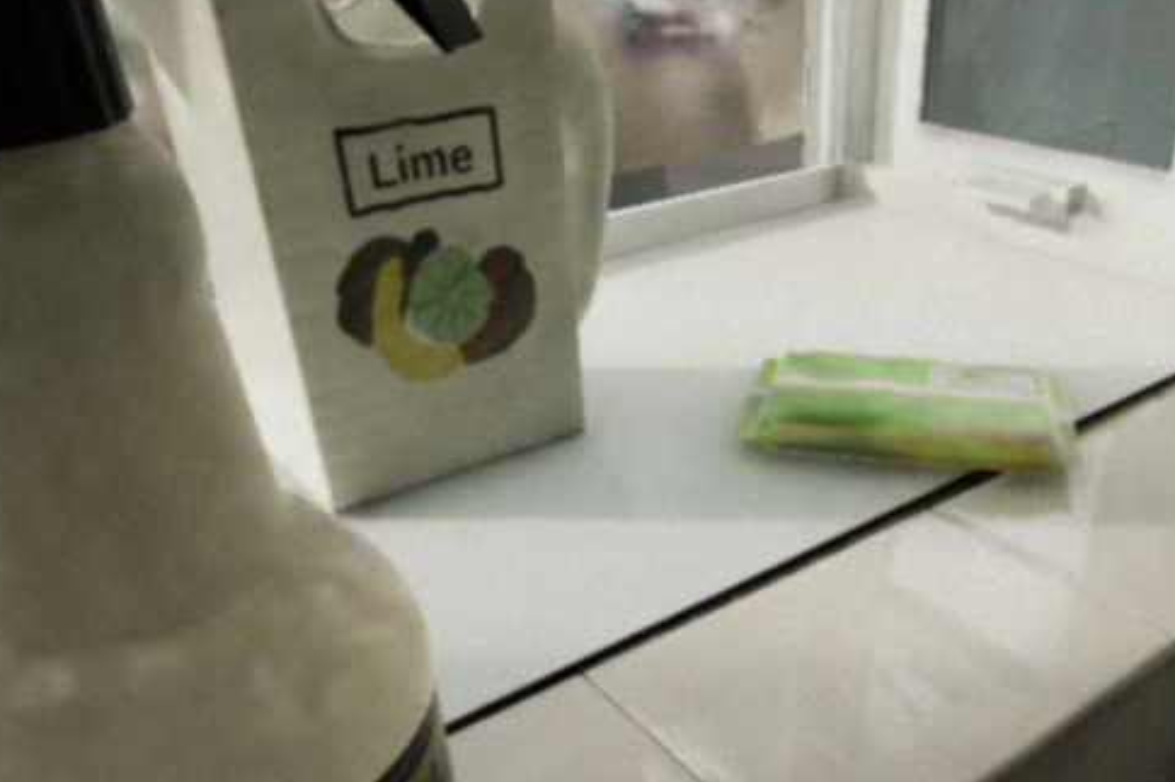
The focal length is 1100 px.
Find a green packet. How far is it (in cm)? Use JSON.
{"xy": [853, 398], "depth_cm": 44.8}
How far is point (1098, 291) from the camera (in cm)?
60.1
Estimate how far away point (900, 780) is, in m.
0.295
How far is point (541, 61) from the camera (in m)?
0.379
